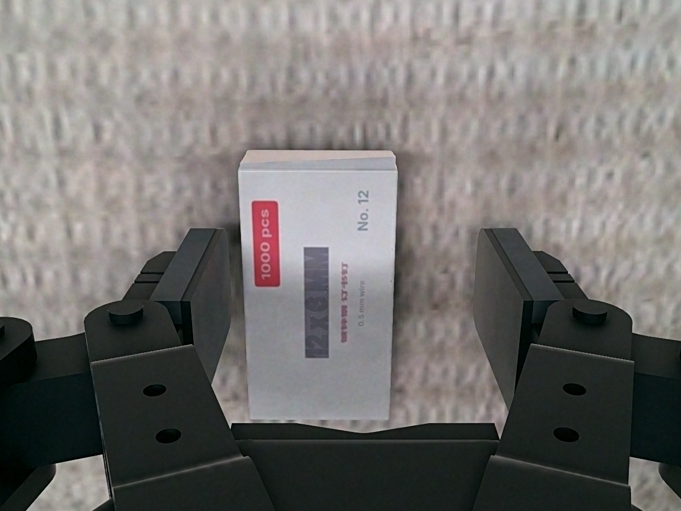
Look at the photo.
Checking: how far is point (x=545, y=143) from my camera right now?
15.6 cm

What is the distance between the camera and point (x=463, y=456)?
8.1 cm

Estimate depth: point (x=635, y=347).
11.2 cm

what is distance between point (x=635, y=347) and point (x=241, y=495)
7.2 cm

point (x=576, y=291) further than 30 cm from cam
Nope

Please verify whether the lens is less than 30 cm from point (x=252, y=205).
Yep

